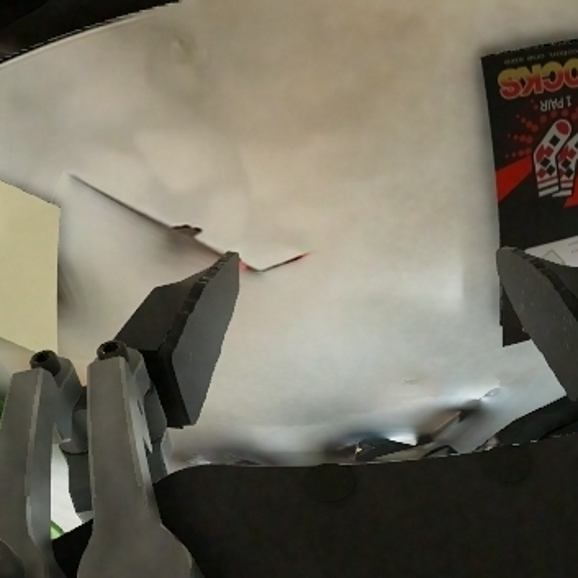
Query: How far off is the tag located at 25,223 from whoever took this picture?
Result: 22.5 centimeters.
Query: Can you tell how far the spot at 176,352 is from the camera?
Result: 7.8 centimeters.
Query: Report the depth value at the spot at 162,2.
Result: 23.8 centimeters.
